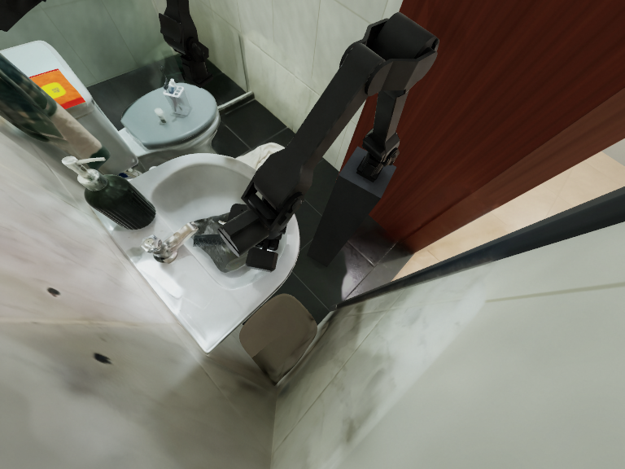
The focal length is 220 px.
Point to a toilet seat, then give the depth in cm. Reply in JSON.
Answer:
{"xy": [209, 125], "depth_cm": 114.3}

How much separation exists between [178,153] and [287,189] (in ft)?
3.589

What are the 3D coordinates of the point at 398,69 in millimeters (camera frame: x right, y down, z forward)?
(104, -199, 268)

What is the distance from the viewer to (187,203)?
2.076 ft

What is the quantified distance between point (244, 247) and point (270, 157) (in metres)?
0.142

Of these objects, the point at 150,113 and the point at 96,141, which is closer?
the point at 96,141

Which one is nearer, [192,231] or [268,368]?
[192,231]

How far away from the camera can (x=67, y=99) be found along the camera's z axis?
68.4 centimetres

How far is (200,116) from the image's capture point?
1113 millimetres

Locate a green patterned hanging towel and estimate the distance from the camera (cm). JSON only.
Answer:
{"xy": [8, 100], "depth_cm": 41.4}

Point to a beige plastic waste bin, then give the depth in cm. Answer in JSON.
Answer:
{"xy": [277, 330], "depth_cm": 104.6}

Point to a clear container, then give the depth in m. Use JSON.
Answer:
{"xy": [181, 103], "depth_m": 1.041}

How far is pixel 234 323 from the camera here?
0.452 m

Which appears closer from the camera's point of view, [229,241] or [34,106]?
[229,241]

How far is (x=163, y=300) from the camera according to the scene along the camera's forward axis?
1.478 ft

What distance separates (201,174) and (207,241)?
0.186 metres

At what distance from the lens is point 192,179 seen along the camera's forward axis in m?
0.612

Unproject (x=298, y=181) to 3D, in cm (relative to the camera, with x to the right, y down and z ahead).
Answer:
(-1.9, -7.3, 30.4)

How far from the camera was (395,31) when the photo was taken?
279 mm

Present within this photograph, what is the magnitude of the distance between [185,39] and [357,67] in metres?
0.596

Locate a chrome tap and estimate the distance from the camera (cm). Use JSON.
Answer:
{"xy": [163, 252], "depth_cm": 45.8}

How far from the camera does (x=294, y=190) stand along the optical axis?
31.3 centimetres

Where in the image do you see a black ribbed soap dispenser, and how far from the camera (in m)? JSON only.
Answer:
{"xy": [128, 207], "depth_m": 0.433}
